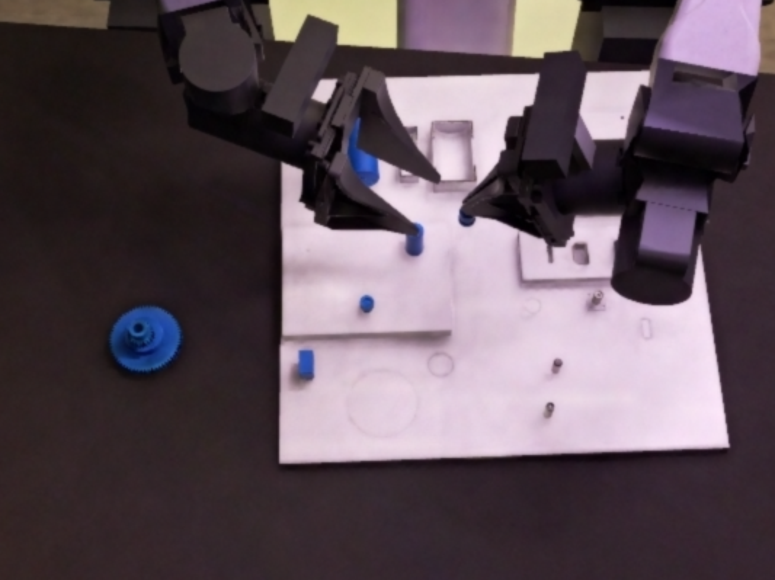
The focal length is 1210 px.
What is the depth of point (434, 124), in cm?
113.6
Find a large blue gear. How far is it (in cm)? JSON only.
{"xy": [163, 342], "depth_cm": 106.6}
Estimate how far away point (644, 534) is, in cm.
101.0
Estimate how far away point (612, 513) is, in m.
1.017
